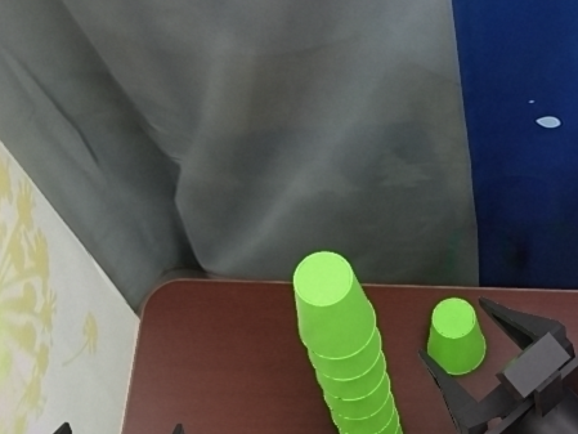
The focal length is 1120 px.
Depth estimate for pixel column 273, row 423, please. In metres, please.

1.149

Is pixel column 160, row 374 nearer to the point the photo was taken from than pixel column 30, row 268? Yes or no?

No.

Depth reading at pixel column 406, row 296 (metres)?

1.188

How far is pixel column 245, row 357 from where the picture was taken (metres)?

1.188

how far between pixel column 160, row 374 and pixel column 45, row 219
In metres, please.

0.270

